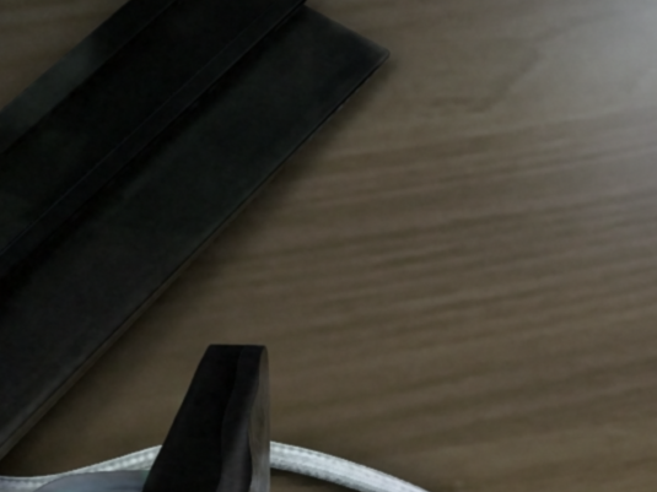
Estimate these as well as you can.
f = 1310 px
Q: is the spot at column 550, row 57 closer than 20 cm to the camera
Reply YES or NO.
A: NO
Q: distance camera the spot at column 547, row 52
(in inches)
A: About 14.9 in.
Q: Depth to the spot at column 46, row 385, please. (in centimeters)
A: Its depth is about 32.8 cm.
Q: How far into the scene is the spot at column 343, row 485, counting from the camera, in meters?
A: I'd estimate 0.338 m.
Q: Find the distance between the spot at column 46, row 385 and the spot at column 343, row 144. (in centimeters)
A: They're about 10.3 cm apart.
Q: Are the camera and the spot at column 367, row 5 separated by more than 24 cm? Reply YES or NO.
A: YES
